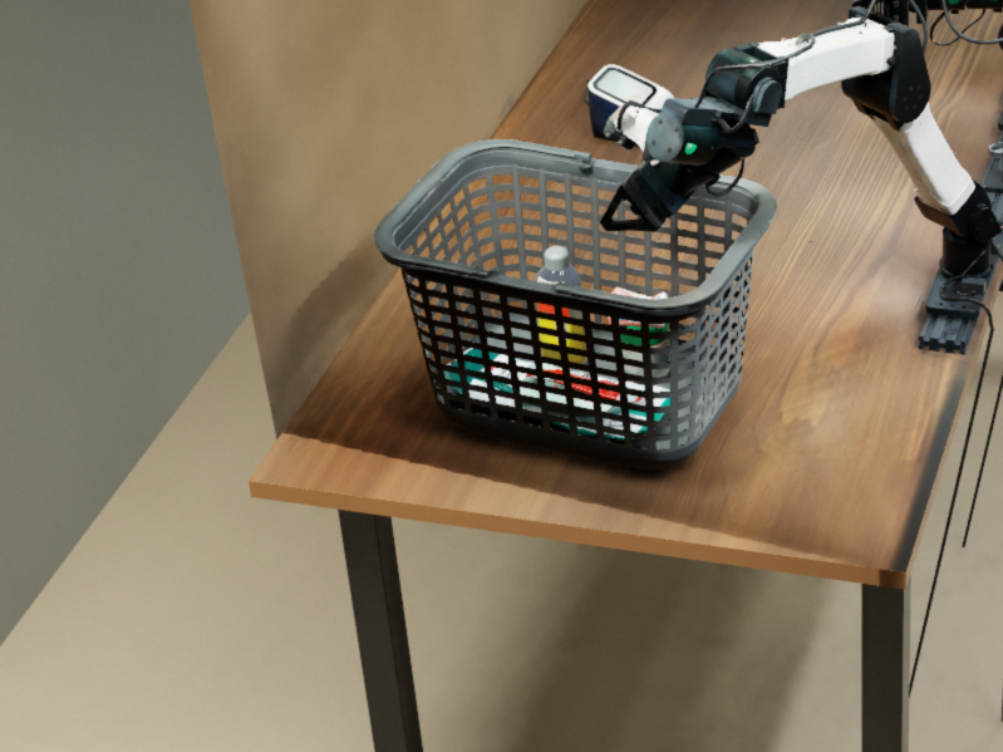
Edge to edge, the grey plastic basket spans 0.4 m.
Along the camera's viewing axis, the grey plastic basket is 2.9 m out.
